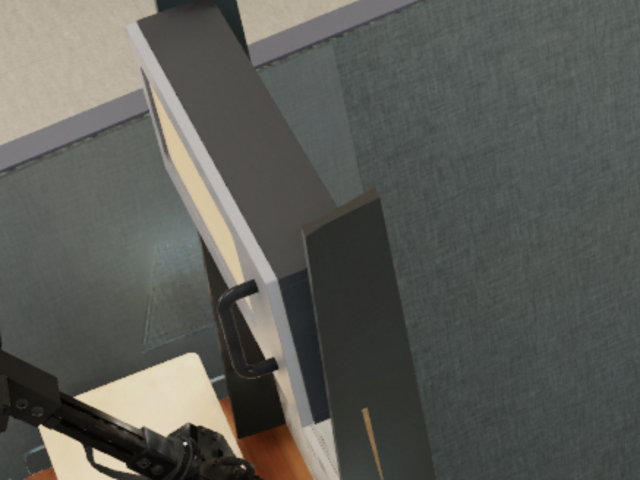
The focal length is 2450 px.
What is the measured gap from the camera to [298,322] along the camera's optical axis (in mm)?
1674

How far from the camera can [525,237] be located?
238.0 cm

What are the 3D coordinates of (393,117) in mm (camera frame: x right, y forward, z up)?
(66, 2215, 111)

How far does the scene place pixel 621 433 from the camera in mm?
2627

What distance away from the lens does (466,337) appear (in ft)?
7.979

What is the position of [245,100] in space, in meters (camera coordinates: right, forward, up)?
(-0.054, 1.782, 0.101)

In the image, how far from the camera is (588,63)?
227.3 centimetres

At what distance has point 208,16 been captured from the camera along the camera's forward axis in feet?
6.099

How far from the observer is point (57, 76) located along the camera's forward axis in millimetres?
3482

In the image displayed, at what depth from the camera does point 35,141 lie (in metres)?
2.092

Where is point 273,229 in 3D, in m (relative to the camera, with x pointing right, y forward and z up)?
(-0.032, 1.679, 0.007)

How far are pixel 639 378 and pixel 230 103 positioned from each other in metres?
0.929

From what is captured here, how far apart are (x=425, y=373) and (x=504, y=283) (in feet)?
0.405

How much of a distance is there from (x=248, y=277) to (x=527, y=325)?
2.587 feet

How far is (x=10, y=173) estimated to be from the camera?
2076 millimetres
